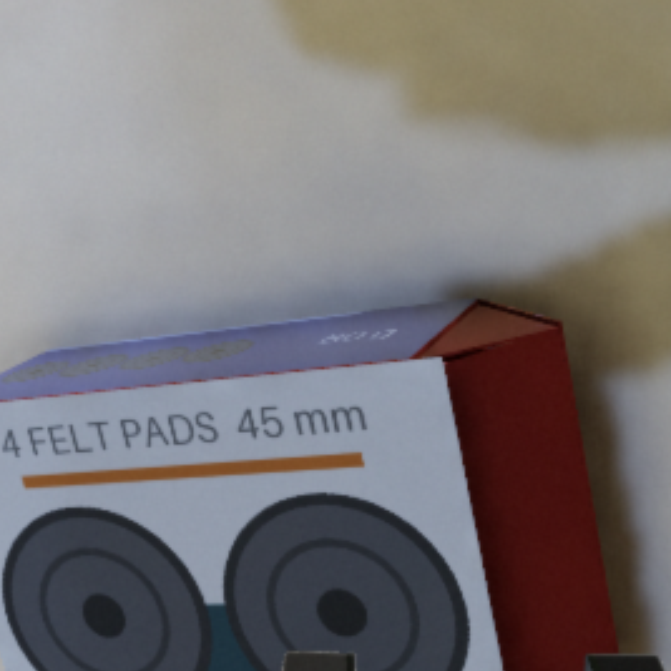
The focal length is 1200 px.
**How far off is the spot at pixel column 647, row 277 from whoever took this picture, in meters? Format: JSON**
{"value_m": 0.221}

**How far off is the spot at pixel column 149, row 179 from whoever took this picture, in meters? Format: JSON**
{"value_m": 0.258}

**How far off is the spot at pixel column 26, row 664 from whoever took this picture, in meters? Format: JSON**
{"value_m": 0.253}

**How far off is the spot at pixel column 420, row 109 from whoever took this picture, in meters? Format: JSON**
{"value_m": 0.229}

**How far off is the spot at pixel column 232, row 285 from whoever took this picture, in meters? Format: JSON**
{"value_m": 0.257}

